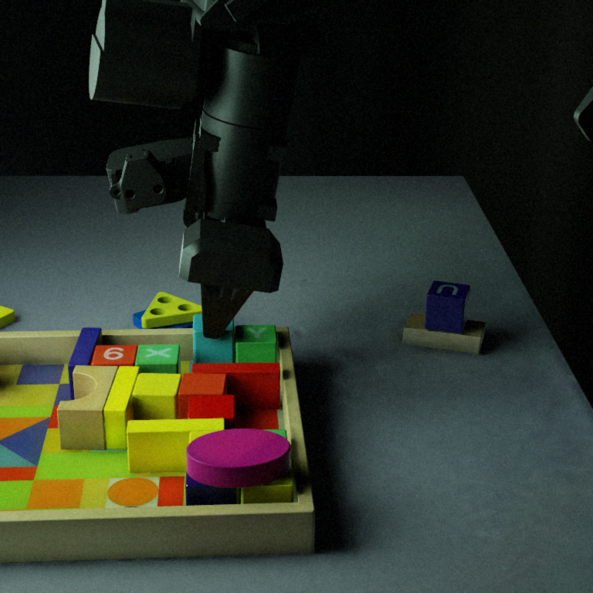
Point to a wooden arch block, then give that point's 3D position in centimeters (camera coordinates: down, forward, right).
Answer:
(91,385), at (5.9, 73.3, -13.6)

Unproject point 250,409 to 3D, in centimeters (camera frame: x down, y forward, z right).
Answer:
(7.7, 75.1, -3.1)

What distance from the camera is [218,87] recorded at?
70.0cm

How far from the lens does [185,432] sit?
0.670 m

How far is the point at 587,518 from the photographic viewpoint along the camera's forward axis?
2.141ft

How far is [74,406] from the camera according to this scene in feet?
2.277

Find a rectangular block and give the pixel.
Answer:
(472, 330)

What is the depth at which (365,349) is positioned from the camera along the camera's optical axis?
0.851 metres

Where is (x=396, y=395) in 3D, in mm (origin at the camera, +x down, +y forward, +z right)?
(70, 785, 71)

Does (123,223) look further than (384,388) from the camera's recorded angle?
Yes

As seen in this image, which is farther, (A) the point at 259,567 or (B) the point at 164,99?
(B) the point at 164,99

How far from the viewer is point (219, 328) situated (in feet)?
2.517

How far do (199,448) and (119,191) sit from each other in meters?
0.187

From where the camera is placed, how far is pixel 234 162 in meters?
0.710

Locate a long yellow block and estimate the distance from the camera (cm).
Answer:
(153, 451), 67.4 cm

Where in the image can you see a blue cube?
(454, 316)

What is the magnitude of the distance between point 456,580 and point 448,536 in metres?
0.039

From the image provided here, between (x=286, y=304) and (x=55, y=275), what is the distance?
212 millimetres

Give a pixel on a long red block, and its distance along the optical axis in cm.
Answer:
[256, 389], 74.5 cm

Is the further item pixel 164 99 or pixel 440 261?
pixel 440 261

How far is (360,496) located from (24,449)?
215 mm

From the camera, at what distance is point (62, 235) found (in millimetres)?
1064

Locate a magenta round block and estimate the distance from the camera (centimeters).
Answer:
(212, 456), 61.6 centimeters
